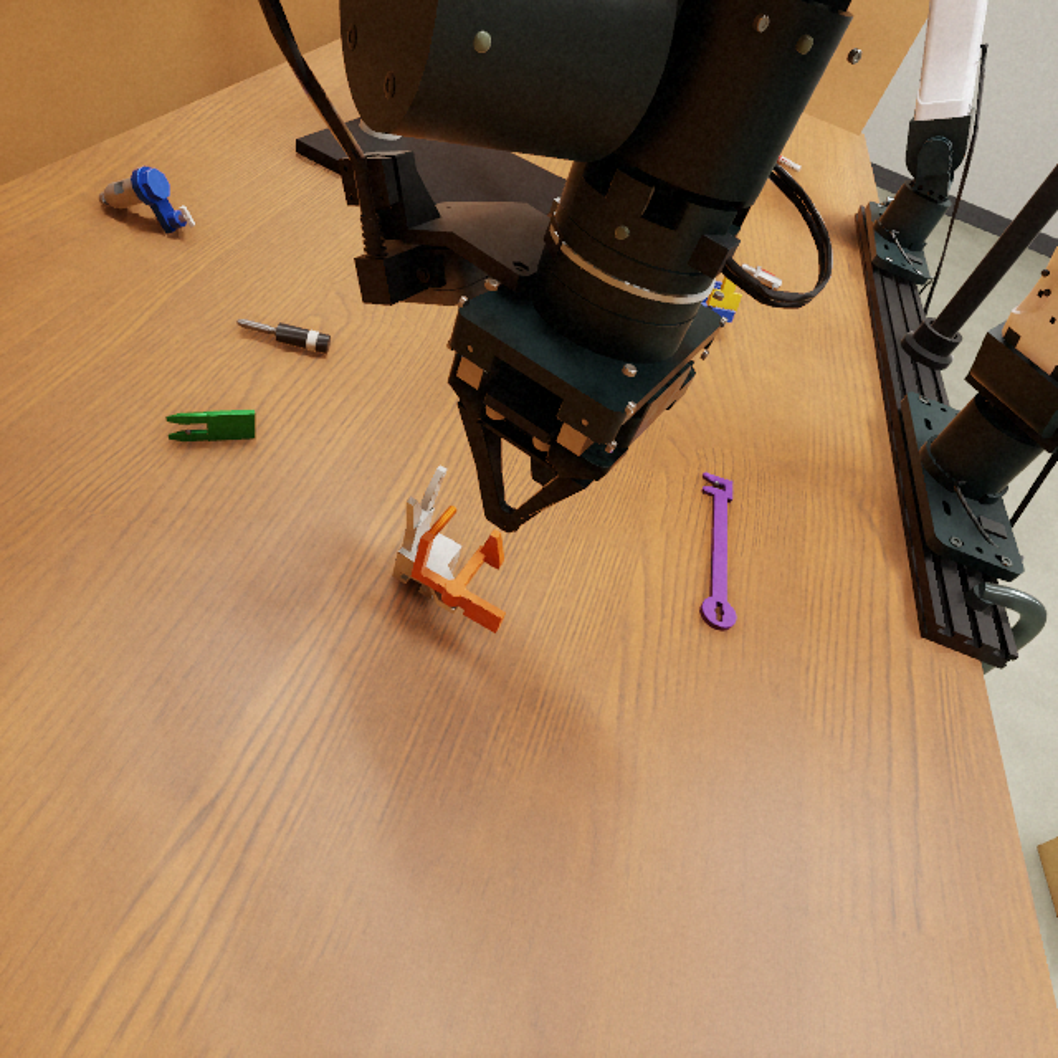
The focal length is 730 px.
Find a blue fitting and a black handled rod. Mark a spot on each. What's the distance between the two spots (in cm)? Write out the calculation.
Blue fitting: pixel (154, 192), depth: about 53.3 cm
Black handled rod: pixel (324, 341), depth: about 50.6 cm
Gap across the image: about 17.6 cm
Depth gap = 53.3 - 50.6 = 2.7 cm
Straight-line distance = sqrt(gap across the image^2 + depth gap^2) = sqrt(17.6^2 + 2.7^2) = 17.8 cm
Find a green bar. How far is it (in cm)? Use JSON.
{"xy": [238, 424], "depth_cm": 43.1}
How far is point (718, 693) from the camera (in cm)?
41.6
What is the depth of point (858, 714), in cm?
43.4
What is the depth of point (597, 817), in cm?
34.7
